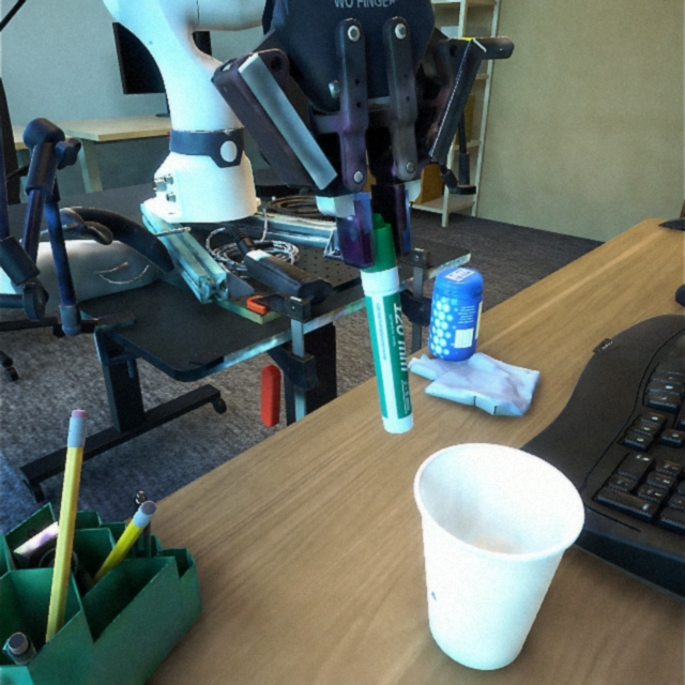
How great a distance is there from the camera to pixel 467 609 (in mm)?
298

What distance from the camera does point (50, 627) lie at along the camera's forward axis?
27.4 cm

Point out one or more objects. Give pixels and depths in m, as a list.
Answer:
- yellow pencil [61,577]: 0.275 m
- headset [119,269]: 0.809 m
- green marker [392,337]: 0.293 m
- paper cup [481,500]: 0.352 m
- cloth [489,384]: 0.588 m
- blue gum bottle [446,329]: 0.632 m

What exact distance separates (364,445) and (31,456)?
151.1 cm

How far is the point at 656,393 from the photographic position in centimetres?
52.1

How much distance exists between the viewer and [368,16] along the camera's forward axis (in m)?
0.24

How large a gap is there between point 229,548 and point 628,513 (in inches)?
11.07

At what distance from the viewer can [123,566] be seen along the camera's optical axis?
0.32 metres

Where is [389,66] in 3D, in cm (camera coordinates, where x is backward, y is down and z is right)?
(-24.6, -12.1, 2.1)

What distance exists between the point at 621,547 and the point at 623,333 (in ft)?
1.24

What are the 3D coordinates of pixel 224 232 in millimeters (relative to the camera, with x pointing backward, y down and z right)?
(-1071, -211, -227)

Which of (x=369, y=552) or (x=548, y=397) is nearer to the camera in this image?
(x=369, y=552)

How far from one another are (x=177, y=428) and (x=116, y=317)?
113.8 centimetres

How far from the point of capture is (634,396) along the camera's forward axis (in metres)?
0.53

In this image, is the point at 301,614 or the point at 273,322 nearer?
the point at 301,614

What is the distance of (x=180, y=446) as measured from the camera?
170.7cm

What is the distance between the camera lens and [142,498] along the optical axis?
275 mm

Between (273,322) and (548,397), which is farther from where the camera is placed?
(273,322)
